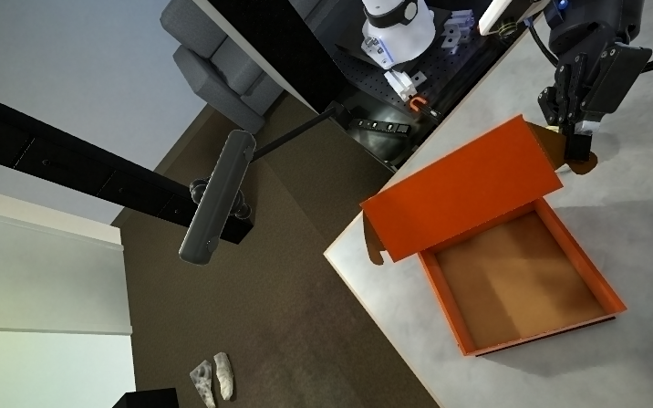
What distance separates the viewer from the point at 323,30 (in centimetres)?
121.3

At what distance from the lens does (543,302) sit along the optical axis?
0.495 metres

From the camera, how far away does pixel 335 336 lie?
59.16 inches

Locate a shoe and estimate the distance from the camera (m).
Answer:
(225, 389), 1.676 m

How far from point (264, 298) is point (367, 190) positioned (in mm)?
894

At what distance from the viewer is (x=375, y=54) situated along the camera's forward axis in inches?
34.02

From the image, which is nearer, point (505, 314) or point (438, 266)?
point (505, 314)

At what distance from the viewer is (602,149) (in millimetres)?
532

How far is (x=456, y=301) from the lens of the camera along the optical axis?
57.0 cm

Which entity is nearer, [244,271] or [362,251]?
[362,251]

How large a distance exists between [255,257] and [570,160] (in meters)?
1.886

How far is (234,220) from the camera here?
2.014 m

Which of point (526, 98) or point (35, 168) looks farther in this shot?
point (35, 168)

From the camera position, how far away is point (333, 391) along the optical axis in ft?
4.623

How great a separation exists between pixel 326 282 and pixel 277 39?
1200mm

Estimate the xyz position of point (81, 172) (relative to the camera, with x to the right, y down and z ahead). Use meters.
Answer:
(-1.108, -0.140, 1.396)

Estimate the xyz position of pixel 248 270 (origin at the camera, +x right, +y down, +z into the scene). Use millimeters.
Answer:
(-512, 438, 2012)

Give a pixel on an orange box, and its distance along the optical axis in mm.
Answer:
(501,287), 536 mm

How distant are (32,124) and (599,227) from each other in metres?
1.879
